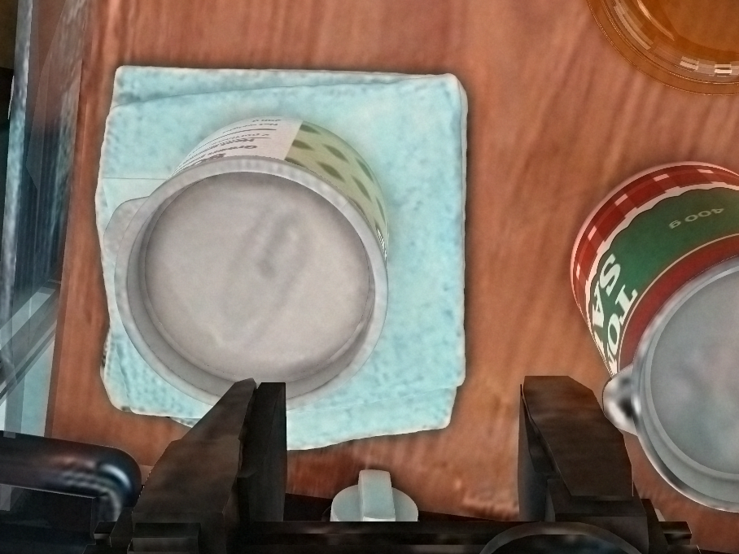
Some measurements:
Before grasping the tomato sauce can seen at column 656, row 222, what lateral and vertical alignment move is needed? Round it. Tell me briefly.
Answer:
Jog 7 cm right and 3 cm up.
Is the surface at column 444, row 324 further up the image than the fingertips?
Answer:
Yes.
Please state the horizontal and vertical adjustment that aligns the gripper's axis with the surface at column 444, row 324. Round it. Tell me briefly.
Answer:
Go 1 cm right and 2 cm down.
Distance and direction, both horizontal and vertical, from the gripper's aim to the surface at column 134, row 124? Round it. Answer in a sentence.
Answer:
Move 8 cm left and 4 cm up to align with the surface at column 134, row 124.
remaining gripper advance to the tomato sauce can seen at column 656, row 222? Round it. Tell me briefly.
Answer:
That'd be 7 cm.
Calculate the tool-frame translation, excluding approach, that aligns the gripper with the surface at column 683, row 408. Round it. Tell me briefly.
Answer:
Move the gripper 7 cm right and 1 cm down.
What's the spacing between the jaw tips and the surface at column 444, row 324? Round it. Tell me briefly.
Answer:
It measures 10 cm.
